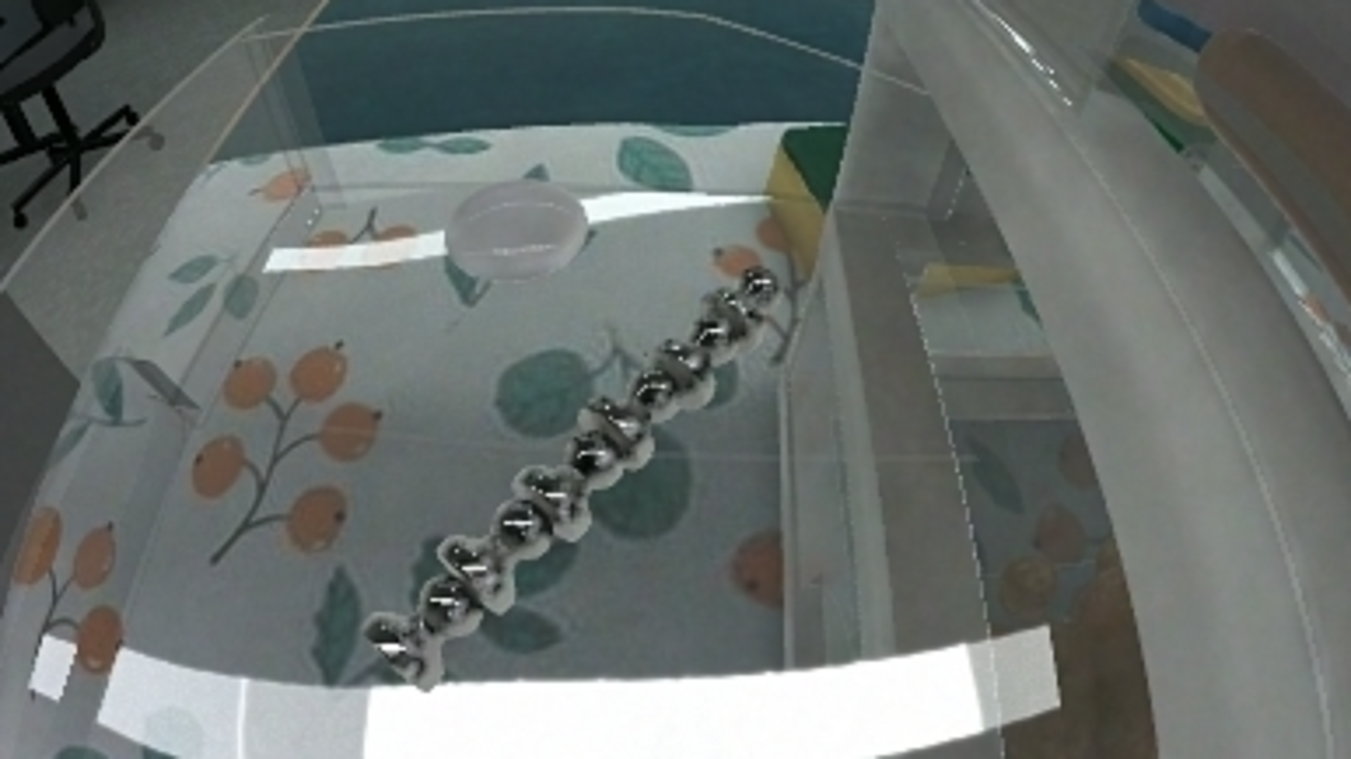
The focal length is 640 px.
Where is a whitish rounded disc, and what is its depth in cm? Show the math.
Position in the image: (505, 246)
Edges: (444, 230), (588, 230)
Span in pixels = 588 - 444 = 144 px
Real span ~ 2.6 cm
Distance from the camera = focal length * real span / span in pixels = 640 * 2.6 / 144 = 11.6 cm
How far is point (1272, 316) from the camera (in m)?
0.029
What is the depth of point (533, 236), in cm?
10.9
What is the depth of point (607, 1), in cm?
40.5
